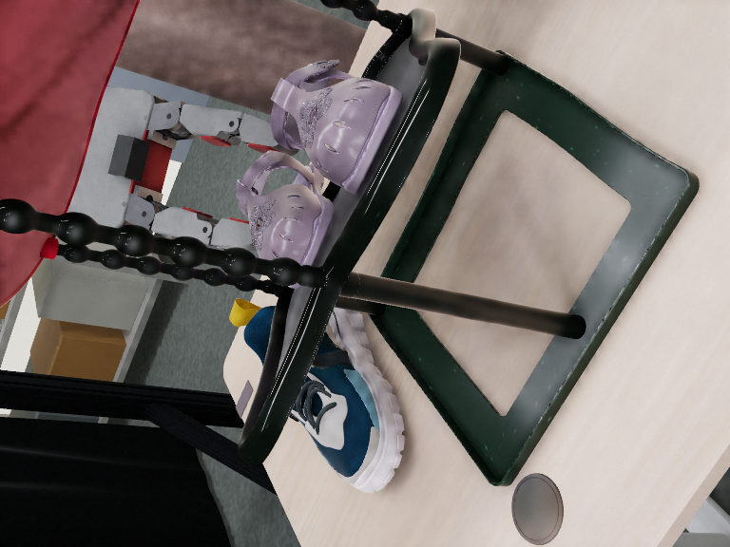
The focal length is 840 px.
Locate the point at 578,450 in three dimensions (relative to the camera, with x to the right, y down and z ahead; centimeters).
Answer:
(14.7, 12.2, 58.0)

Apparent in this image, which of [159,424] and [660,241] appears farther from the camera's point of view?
[159,424]

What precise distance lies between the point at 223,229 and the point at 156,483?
5.746ft

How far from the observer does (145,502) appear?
2.261m

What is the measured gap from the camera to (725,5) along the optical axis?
545 mm

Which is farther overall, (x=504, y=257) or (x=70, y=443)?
(x=70, y=443)

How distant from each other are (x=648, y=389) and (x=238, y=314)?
1.329 ft

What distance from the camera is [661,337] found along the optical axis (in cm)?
54.1

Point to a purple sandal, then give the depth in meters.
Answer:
(308, 86), 0.654 meters

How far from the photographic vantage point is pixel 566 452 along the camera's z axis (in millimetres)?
588

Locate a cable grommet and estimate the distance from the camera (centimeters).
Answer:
(538, 527), 59.5 centimeters

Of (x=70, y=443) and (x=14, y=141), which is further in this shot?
(x=70, y=443)

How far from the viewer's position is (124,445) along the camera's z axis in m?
2.442

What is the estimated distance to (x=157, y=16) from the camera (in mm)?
988

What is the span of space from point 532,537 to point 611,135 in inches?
11.51

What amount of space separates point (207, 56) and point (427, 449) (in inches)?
22.99

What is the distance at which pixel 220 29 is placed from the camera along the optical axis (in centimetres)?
102.9

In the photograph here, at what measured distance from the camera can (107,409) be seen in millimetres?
1913

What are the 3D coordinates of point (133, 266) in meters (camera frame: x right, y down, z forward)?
(-0.183, -0.006, 0.665)
